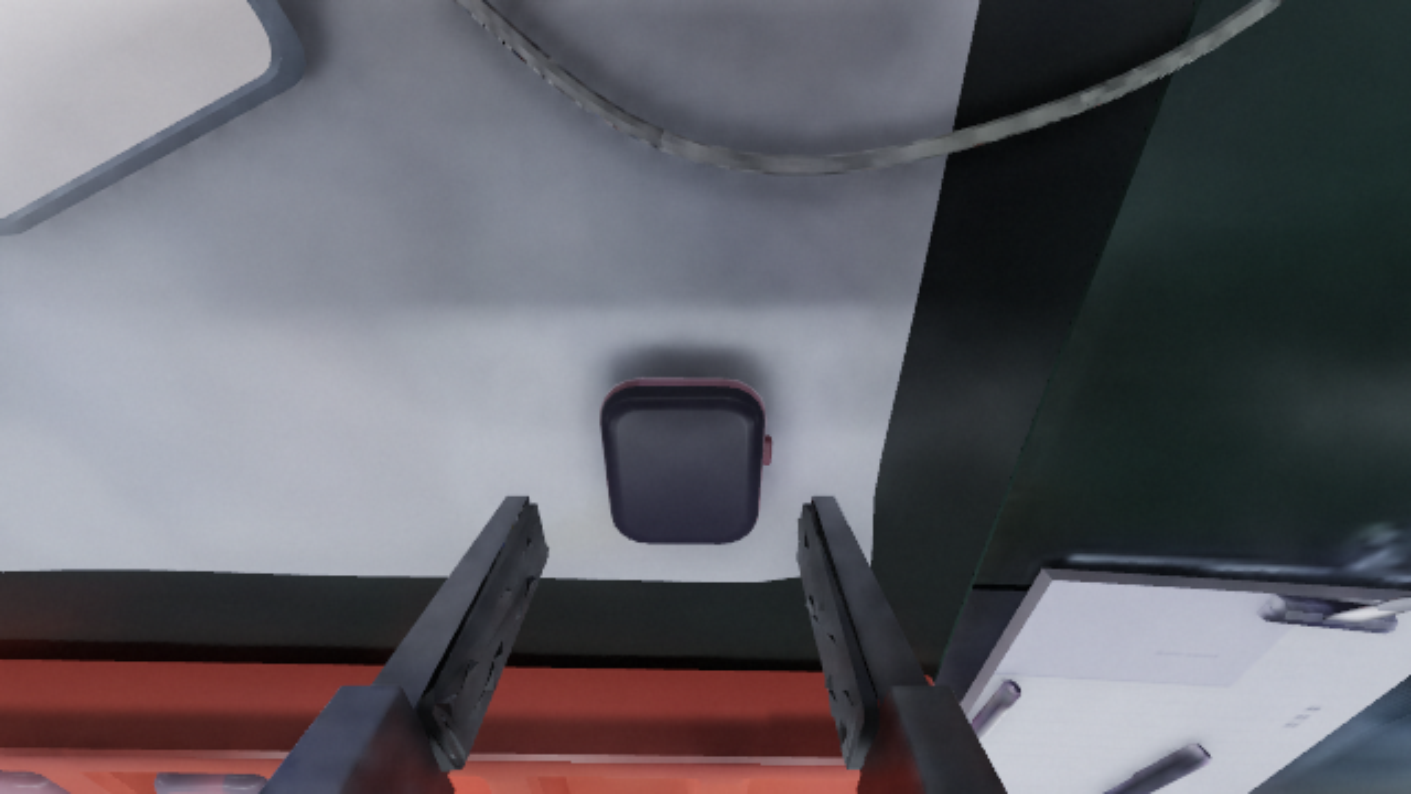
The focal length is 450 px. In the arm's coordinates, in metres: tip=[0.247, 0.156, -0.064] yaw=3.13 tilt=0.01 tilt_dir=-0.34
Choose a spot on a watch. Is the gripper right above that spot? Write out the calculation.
Watch: at (693, 433)
Where the gripper would land: (675, 485)
Error right in the picture ≈ 0.005 m
Error up in the picture ≈ 0.015 m
Picture right, in the arm's axes = (cos(yaw), sin(yaw)) = (cos(3.13), sin(3.13)) = (-1.000, 0.012)
Picture up, in the arm's axes = (-sin(yaw), cos(yaw)) = (-0.012, -1.000)
Move = error right × picture right + error up × picture up = 0.005 × (-1.000, 0.012) + 0.015 × (-0.012, -1.000) = (-0.005, -0.015) m
Goal = tip + move = (0.247, 0.156) + (-0.005, -0.015) = (0.242, 0.141) m
Length of the move = √((-0.005)² + (-0.015)²) = 0.016 m
Lined up (within 0.02 m)? 0.016 < 0.02, so yes
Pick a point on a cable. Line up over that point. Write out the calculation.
Cable: at (733, 157)
Where the gripper would land: (675, 485)
Error right in the picture ≈ 0.012 m
Error up in the picture ≈ 0.068 m
Picture right, in the arm's axes = (cos(yaw), sin(yaw)) = (cos(3.13), sin(3.13)) = (-1.000, 0.012)
Picture up, in the arm's axes = (-sin(yaw), cos(yaw)) = (-0.012, -1.000)
Move = error right × picture right + error up × picture up = 0.012 × (-1.000, 0.012) + 0.068 × (-0.012, -1.000) = (-0.013, -0.068) m
Goal = tip + move = (0.247, 0.156) + (-0.013, -0.068) = (0.234, 0.088) m
Length of the move = √((-0.013)² + (-0.068)²) = 0.069 m
Lined up to begin with (within 0.02 m)? 0.069 ≥ 0.02, so no
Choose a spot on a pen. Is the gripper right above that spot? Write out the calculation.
Pen: at (1002, 695)
Where the gripper would land: (675, 485)
Error right in the picture ≈ 0.162 m
Error up in the picture ≈ -0.176 m
Picture right, in the arm's axes = (cos(yaw), sin(yaw)) = (cos(3.13), sin(3.13)) = (-1.000, 0.012)
Picture up, in the arm's axes = (-sin(yaw), cos(yaw)) = (-0.012, -1.000)
Move = error right × picture right + error up × picture up = 0.162 × (-1.000, 0.012) + (-0.176) × (-0.012, -1.000) = (-0.160, 0.178) m
Goal = tip + move = (0.247, 0.156) + (-0.160, 0.178) = (0.087, 0.334) m
Length of the move = √((-0.160)² + 0.178²) = 0.239 m
Lined up (within 0.02 m)? 0.239 ≥ 0.02, so no
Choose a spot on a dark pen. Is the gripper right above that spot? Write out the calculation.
Dark pen: at (1154, 781)
Where the gripper would land: (675, 485)
Error right in the picture ≈ 0.276 m
Error up in the picture ≈ -0.259 m
Picture right, in the arm's axes = (cos(yaw), sin(yaw)) = (cos(3.13), sin(3.13)) = (-1.000, 0.012)
Picture up, in the arm's axes = (-sin(yaw), cos(yaw)) = (-0.012, -1.000)
Move = error right × picture right + error up × picture up = 0.276 × (-1.000, 0.012) + (-0.259) × (-0.012, -1.000) = (-0.273, 0.262) m
Goal = tip + move = (0.247, 0.156) + (-0.273, 0.262) = (-0.026, 0.418) m
Length of the move = √((-0.273)² + 0.262²) = 0.378 m
Lined up (within 0.02 m)? 0.378 ≥ 0.02, so no
